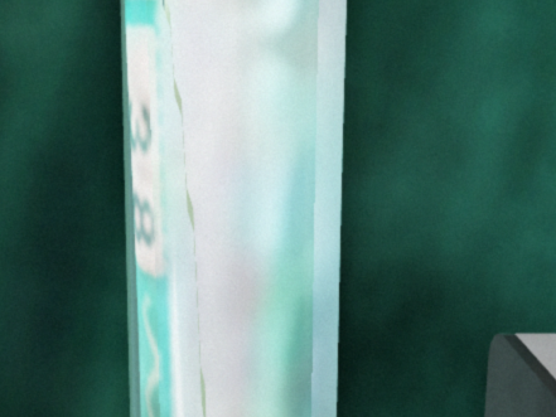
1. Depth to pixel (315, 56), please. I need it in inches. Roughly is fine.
3 inches
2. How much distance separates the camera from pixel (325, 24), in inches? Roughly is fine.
3 inches
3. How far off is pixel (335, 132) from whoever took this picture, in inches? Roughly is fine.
4 inches
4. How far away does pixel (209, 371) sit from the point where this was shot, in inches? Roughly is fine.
3 inches
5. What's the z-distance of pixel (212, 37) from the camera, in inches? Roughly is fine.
3 inches
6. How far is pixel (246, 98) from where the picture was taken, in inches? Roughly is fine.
3 inches
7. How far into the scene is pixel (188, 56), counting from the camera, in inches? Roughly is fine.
3 inches
